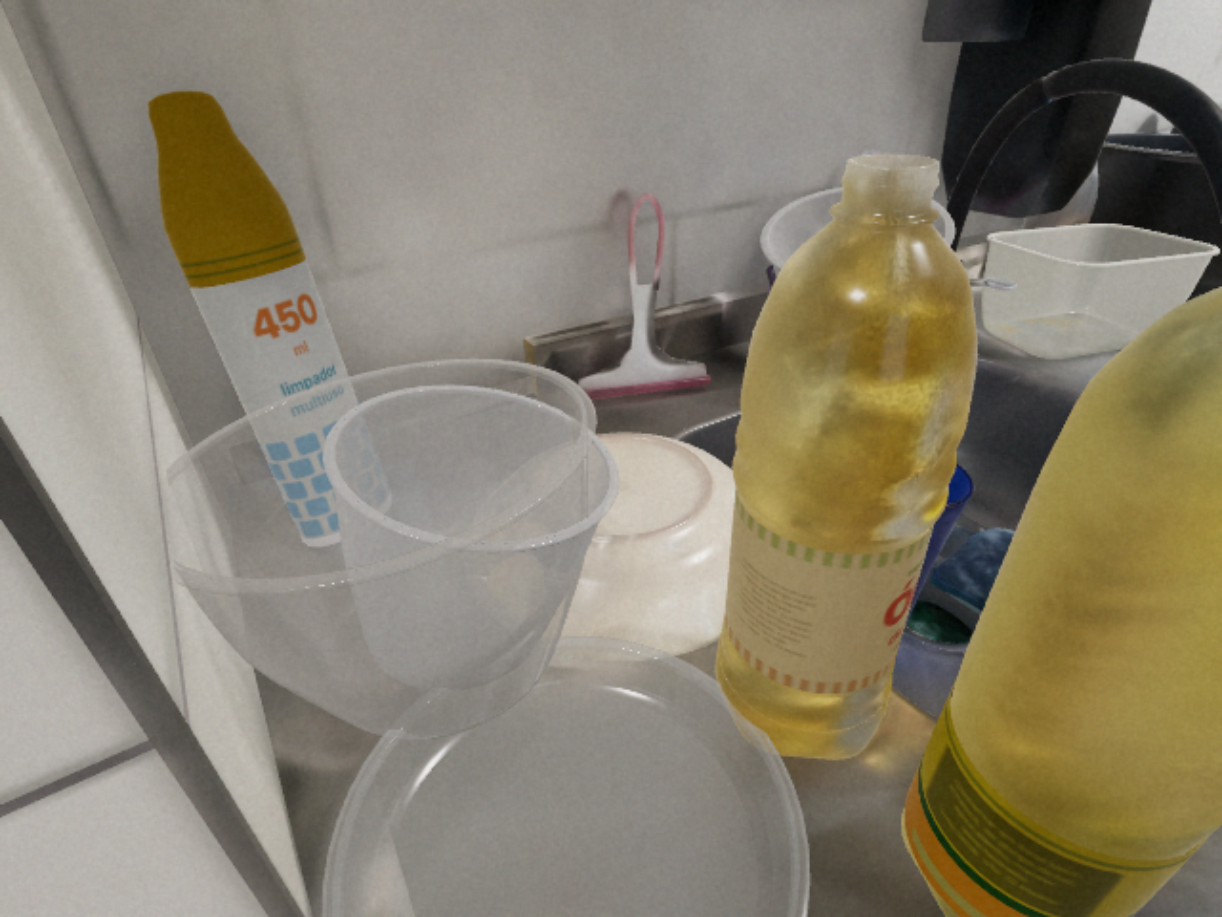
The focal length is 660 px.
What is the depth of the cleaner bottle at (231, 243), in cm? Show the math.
True size ≈ 6.2 cm
Endpoints: (179, 265), (292, 220)
Apparent size = √((292 - 179)² + (265 - 220)²) = 122 px
Depth = focal length · true size / apparent size = 660 · 6.2 / 122 = 33.5 cm
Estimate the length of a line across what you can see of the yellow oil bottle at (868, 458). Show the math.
True size ≈ 7.1 cm
Endpoints: (735, 435), (952, 473)
Apparent size = √((952 - 735)² + (473 - 435)²) = 220 px
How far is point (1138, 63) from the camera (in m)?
0.42
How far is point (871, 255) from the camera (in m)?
0.19
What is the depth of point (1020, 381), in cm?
61.9
